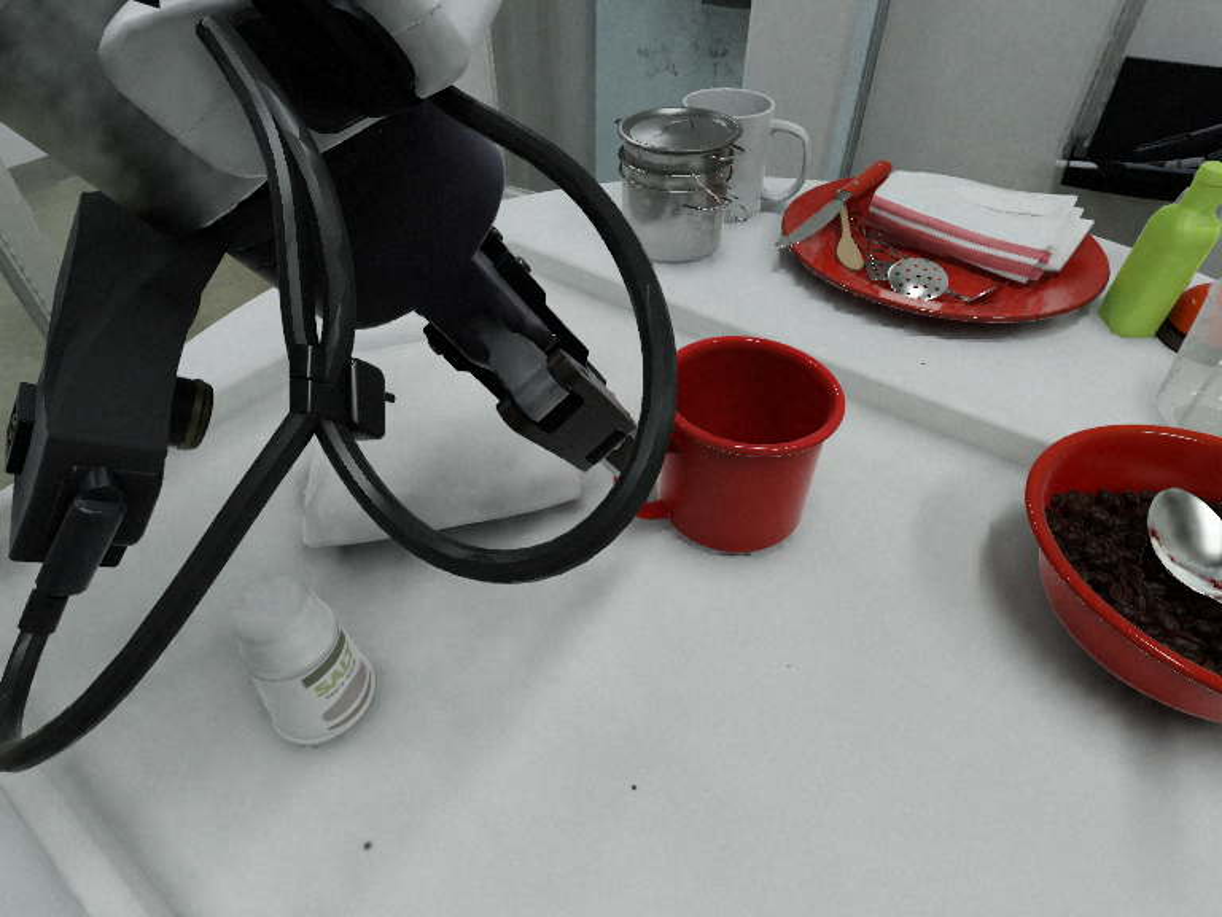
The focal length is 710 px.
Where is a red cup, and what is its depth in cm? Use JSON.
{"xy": [724, 441], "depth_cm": 31.3}
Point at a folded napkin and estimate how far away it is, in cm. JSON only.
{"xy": [915, 209], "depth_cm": 59.7}
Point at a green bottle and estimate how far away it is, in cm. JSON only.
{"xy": [1155, 288], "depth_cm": 49.5}
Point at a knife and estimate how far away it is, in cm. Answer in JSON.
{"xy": [853, 190], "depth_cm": 64.4}
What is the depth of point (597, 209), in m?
0.116
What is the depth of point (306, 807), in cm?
28.1
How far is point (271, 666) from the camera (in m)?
0.265
